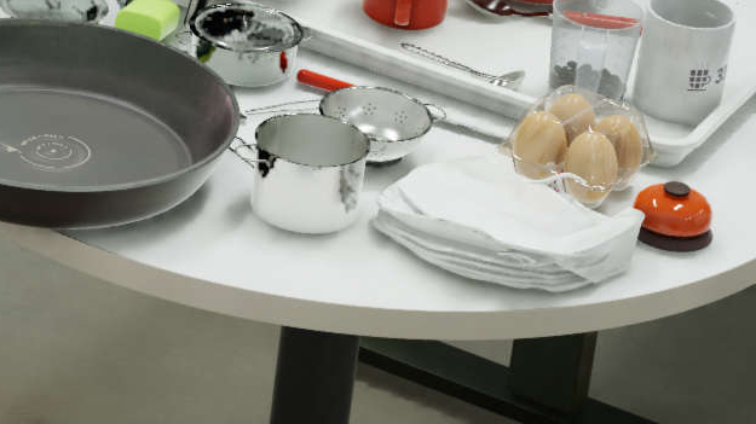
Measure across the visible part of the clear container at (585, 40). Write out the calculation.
Real size ≈ 7.5 cm
Opposite edges: (551, 36), (636, 46)
Size in the image = √((636 − 551)² + (46 − 36)²) = 86 px
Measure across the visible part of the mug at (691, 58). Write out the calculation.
Real size ≈ 8.0 cm
Opposite edges: (638, 50), (728, 65)
Size in the image = √((728 − 638)² + (65 − 50)²) = 91 px
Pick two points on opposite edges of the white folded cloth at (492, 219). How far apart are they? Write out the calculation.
Real size ≈ 21.7 cm
Opposite edges: (378, 195), (634, 249)
Size in the image = √((634 − 378)² + (249 − 195)²) = 262 px
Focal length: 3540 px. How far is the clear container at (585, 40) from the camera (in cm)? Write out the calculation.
Distance = focal length × real size ÷ size in the image = 3540 × 7.5 ÷ 86 = 308.7 cm
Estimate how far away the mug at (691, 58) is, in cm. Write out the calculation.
Distance = focal length × real size ÷ size in the image = 3540 × 8.0 ÷ 91 = 311.2 cm
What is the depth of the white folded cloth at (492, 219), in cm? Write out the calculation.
Distance = focal length × real size ÷ size in the image = 3540 × 21.7 ÷ 262 = 293.2 cm
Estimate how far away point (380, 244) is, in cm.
290.4
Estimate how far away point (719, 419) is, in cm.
412.7
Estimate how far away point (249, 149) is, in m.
3.028
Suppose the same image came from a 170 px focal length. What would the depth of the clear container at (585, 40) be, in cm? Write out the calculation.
Distance = focal length × real size ÷ size in the image = 170 × 7.5 ÷ 86 = 14.8 cm
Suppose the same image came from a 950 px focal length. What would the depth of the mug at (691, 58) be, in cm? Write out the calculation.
Distance = focal length × real size ÷ size in the image = 950 × 8.0 ÷ 91 = 83.5 cm
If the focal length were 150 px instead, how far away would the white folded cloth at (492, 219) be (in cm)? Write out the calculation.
Distance = focal length × real size ÷ size in the image = 150 × 21.7 ÷ 262 = 12.4 cm
